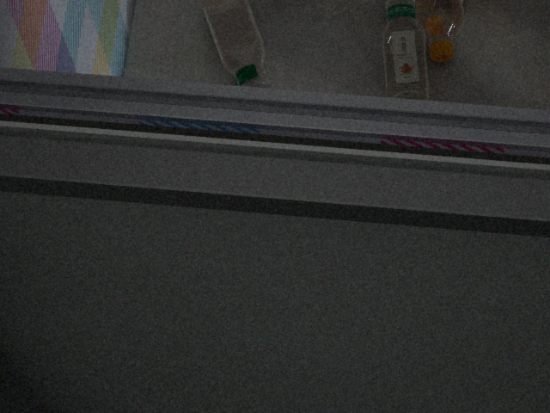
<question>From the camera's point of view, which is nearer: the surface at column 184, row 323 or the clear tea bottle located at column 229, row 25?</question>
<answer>the surface at column 184, row 323</answer>
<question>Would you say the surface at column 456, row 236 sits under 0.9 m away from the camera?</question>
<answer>no</answer>
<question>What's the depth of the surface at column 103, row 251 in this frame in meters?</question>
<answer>1.37 m</answer>
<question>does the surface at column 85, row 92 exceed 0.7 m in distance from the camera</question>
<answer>yes</answer>
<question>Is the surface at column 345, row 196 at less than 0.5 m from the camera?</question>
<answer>no</answer>
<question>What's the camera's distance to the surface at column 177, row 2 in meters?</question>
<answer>2.31 m</answer>
